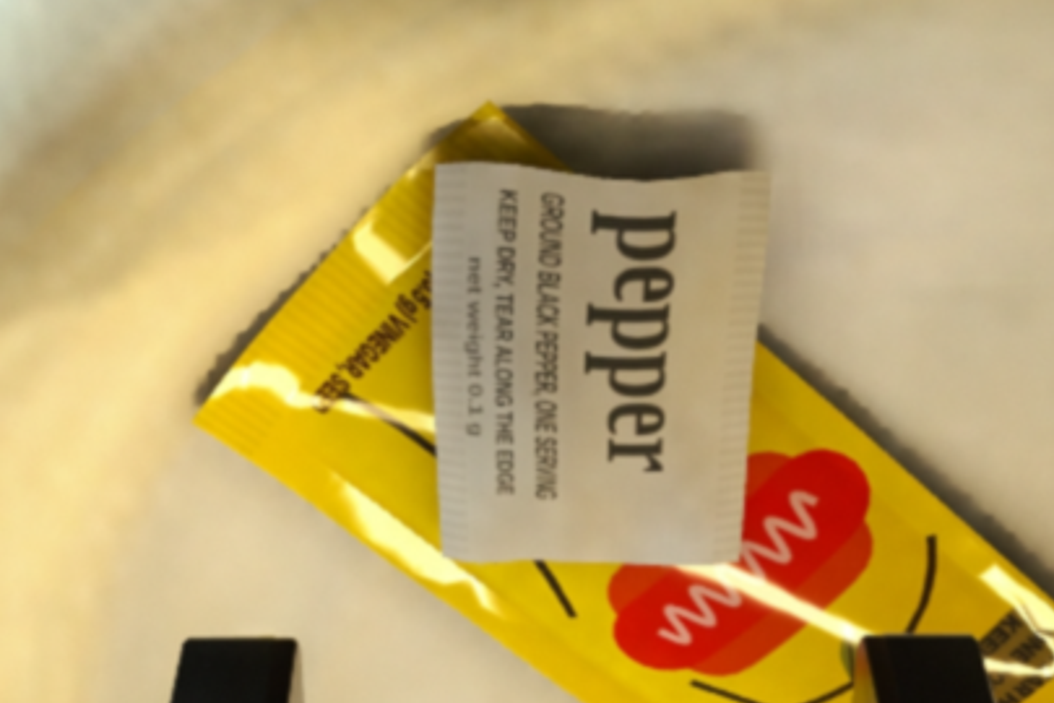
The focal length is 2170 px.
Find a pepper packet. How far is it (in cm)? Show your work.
Position in the image: (553, 376)
Edge pixels: (432, 361), (751, 373)
Apparent size = √((751 - 432)² + (373 - 361)²) = 319 px
Real size ≈ 2.5 cm
Distance from the camera = focal length · real size / apparent size = 2170 · 2.5 / 319 = 17.0 cm
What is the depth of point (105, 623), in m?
0.184
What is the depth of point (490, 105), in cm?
15.6
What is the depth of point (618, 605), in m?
0.179
